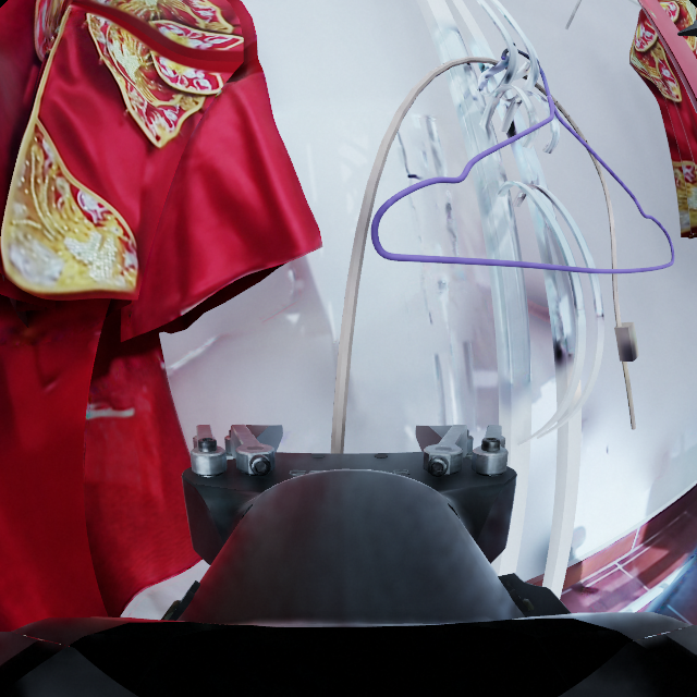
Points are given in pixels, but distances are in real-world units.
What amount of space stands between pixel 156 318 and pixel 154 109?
25.3 centimetres

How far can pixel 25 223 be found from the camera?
0.143 meters

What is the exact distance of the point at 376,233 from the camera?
0.190 m

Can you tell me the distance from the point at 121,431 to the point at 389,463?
47.7 centimetres

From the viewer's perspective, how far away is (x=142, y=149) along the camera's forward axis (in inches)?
10.63

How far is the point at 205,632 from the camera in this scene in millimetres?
38

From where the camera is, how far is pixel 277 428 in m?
0.176

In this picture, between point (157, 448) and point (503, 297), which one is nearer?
point (503, 297)

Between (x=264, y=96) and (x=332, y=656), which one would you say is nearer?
(x=332, y=656)

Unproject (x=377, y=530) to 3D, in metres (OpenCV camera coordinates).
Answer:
(0.003, 0.021, 0.034)

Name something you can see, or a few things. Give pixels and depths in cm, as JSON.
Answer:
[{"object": "purple hanger", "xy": [378, 247], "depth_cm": 19.1}, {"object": "thin cable", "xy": [371, 181], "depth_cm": 16.7}, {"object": "white clothes rack", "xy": [570, 361], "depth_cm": 28.5}]

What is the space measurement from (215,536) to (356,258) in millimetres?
135

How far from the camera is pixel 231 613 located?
0.069ft

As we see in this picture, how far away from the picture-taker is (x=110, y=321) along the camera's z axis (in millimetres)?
410

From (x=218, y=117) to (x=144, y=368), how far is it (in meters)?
0.389

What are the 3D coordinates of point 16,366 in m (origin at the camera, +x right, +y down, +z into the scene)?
(-0.277, 0.015, 0.182)

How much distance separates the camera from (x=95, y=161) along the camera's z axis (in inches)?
8.62

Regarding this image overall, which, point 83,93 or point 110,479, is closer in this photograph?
point 83,93
